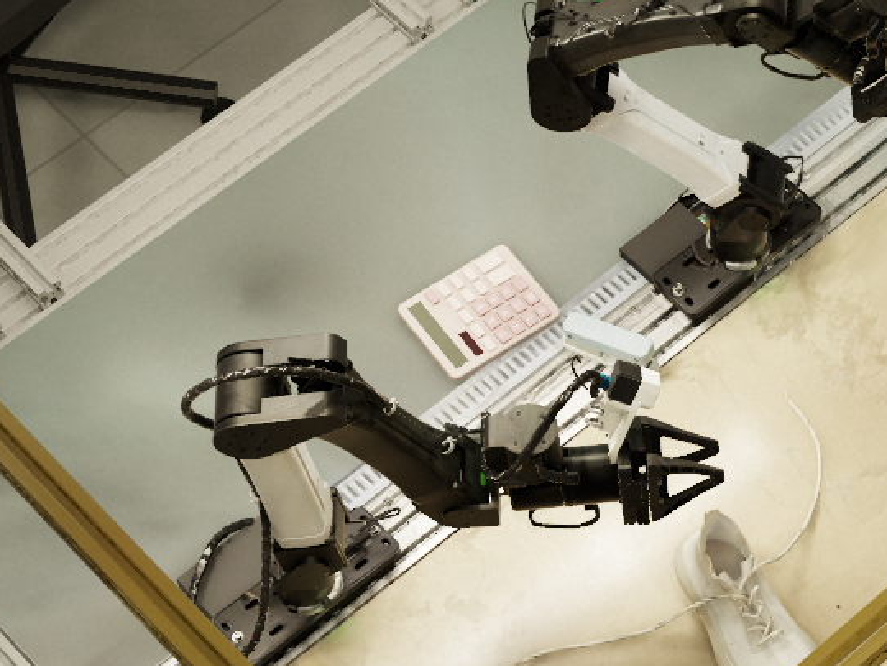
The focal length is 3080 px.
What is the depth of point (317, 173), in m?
3.482
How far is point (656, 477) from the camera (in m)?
2.973
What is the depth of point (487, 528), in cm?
323.1
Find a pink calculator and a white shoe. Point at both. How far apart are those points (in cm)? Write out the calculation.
Pink calculator: pixel (487, 326), depth ≈ 335.6 cm
White shoe: pixel (713, 559), depth ≈ 318.9 cm
Offset across the image ≈ 34.9 cm
Depth offset = 335.6 − 318.9 = 16.7 cm
Distance = √(offset across the image² + depth offset²) = √(34.9² + 16.7²) = 38.7 cm
